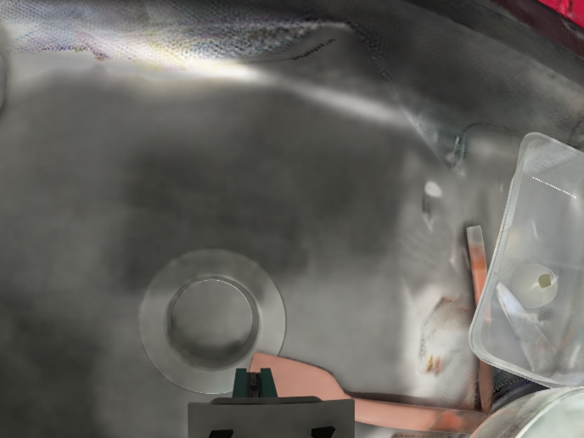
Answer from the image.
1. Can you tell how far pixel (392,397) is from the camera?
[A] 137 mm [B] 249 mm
B
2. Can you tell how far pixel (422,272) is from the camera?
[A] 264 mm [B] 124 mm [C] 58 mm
A
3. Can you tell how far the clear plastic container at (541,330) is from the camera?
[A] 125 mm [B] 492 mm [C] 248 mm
C
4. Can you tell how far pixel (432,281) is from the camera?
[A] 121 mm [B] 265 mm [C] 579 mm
B
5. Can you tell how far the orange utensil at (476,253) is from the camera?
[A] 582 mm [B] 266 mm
B
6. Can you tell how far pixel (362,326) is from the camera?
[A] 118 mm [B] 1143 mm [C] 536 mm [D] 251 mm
D
